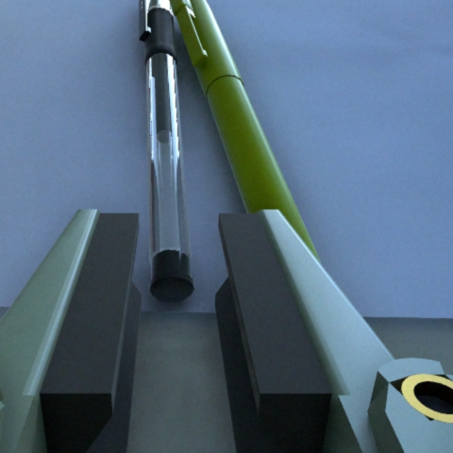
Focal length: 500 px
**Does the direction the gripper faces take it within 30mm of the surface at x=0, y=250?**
No.

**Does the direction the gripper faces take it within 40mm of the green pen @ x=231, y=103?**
Yes.

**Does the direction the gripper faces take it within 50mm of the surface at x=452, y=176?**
No.

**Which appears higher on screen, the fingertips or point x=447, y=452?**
The fingertips are higher in the frame.

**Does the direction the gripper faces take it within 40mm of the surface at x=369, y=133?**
No.

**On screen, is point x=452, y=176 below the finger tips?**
No.

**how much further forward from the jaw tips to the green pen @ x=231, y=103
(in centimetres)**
Moving straight along its axis, the tool tip reaches the level of the green pen @ x=231, y=103 after 5.5cm.

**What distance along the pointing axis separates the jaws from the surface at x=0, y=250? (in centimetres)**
Moving straight along its axis, the tool tip reaches the level of the surface at x=0, y=250 after 2.0cm.

